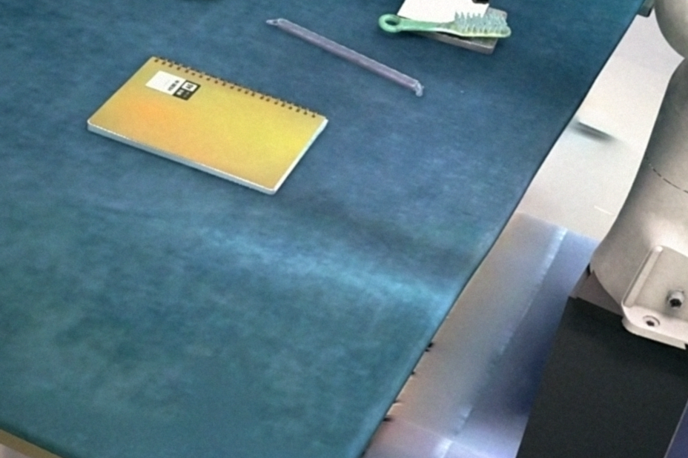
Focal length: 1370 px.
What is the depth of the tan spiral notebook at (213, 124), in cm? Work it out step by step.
Actual size ≈ 21.1 cm
Opposite edges: (117, 91), (302, 156)
Size in pixels = √((302 − 117)² + (156 − 91)²) = 196 px
Distance = focal length × actual size ÷ size in pixels = 1370 × 21.1 ÷ 196 = 147.5 cm
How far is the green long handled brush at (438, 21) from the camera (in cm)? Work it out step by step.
Actual size ≈ 16.0 cm
Opposite edges: (378, 18), (507, 26)
Size in pixels = √((507 − 378)² + (26 − 18)²) = 129 px
Distance = focal length × actual size ÷ size in pixels = 1370 × 16.0 ÷ 129 = 169.9 cm
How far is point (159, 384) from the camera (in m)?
1.122
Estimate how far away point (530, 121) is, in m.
1.559
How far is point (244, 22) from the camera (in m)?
1.633
